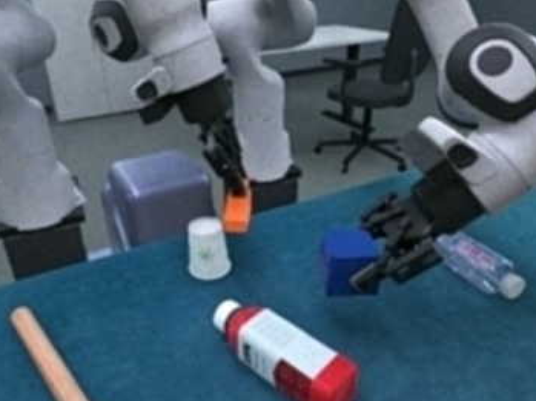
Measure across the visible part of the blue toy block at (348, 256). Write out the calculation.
Actual size: about 8.2 cm
Edge pixels: (348, 230), (348, 296)
Size in the image = 296 - 230 = 66 px
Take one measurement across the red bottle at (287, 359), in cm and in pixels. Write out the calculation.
Actual size: about 7.2 cm
Edge pixels: (270, 383), (307, 334)
Size in the image = sqrt((307 - 270)^2 + (383 - 334)^2) = 61 px
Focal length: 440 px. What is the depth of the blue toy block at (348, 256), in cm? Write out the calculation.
Depth = focal length * actual size / size in the image = 440 * 8.2 / 66 = 54.7 cm
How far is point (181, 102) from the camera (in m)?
0.581
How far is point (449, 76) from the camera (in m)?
0.482
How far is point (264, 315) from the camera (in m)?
0.556
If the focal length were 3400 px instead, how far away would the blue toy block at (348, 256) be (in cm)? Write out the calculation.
Depth = focal length * actual size / size in the image = 3400 * 8.2 / 66 = 422.4 cm
